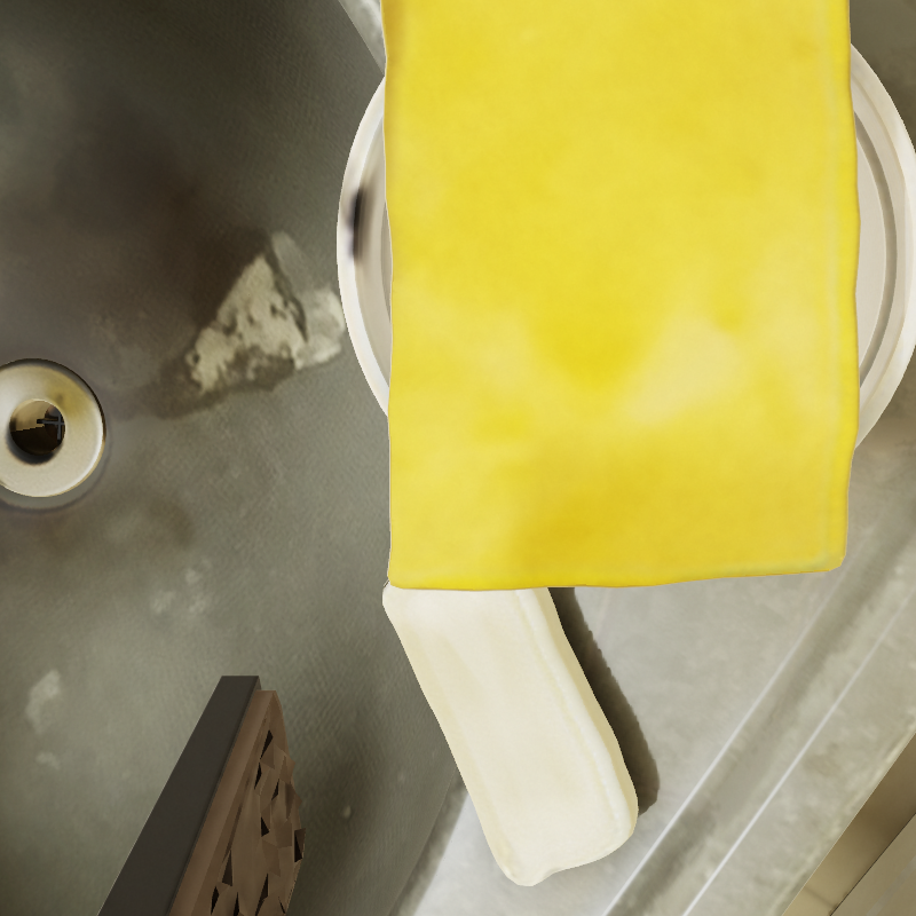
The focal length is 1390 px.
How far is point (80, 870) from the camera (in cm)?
54.2
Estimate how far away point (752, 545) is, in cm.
21.5
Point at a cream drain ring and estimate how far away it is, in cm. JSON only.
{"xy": [34, 439], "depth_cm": 59.4}
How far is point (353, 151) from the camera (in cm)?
23.3
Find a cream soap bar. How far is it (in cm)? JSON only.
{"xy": [532, 694], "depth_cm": 34.5}
